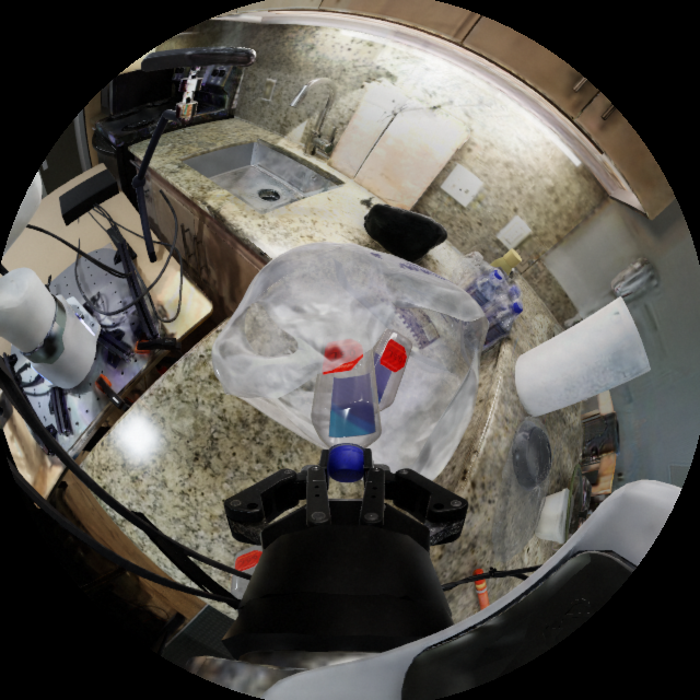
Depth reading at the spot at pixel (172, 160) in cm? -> 52.6 centimetres
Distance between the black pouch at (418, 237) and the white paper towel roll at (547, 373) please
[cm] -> 42.9 centimetres
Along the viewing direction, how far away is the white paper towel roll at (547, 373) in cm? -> 37.0 centimetres
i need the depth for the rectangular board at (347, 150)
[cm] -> 71.5 centimetres
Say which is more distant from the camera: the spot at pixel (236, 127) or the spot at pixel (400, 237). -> the spot at pixel (236, 127)
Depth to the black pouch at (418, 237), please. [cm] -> 55.7 centimetres
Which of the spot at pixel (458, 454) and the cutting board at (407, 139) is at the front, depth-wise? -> the spot at pixel (458, 454)
